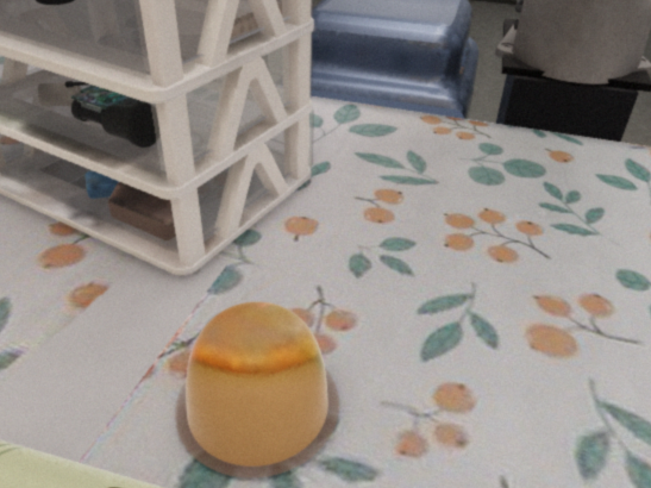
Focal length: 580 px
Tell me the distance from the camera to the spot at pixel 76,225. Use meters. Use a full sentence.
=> The distance between the camera and the spot at pixel 76,225 comes out to 0.419 meters.
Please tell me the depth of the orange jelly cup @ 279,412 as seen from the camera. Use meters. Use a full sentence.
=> In this image, the depth of the orange jelly cup @ 279,412 is roughly 0.264 meters.
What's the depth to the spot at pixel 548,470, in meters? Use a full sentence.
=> The photo places the spot at pixel 548,470 at a depth of 0.282 meters.
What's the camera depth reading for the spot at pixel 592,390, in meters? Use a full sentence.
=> The depth of the spot at pixel 592,390 is 0.322 meters.
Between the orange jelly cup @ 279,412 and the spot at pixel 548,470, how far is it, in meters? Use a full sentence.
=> Measured in 3D, the distance from the spot at pixel 548,470 to the orange jelly cup @ 279,412 is 0.135 meters.
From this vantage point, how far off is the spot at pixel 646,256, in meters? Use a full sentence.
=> The camera sees the spot at pixel 646,256 at a depth of 0.419 meters.
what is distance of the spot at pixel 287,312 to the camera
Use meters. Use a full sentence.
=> The camera depth at the spot at pixel 287,312 is 0.285 meters.
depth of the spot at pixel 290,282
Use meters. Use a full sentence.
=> The camera sees the spot at pixel 290,282 at a depth of 0.386 meters.
